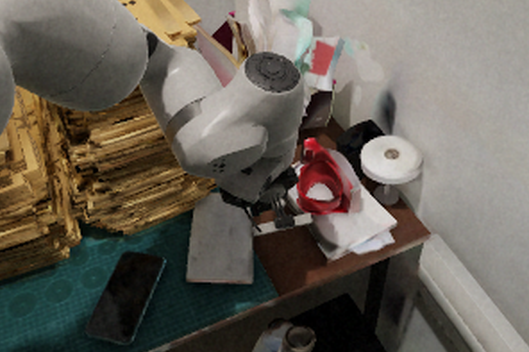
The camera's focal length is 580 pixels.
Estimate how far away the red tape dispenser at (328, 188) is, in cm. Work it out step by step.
Physical span ≈ 12.5 cm
Edges: (328, 148), (328, 213)
Span in the image = 213 - 148 = 65 px
Depth = focal length · physical span / span in the image = 580 · 12.5 / 65 = 111.5 cm
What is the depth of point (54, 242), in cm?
100.3
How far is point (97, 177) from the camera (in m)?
0.984
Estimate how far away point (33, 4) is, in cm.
40.5
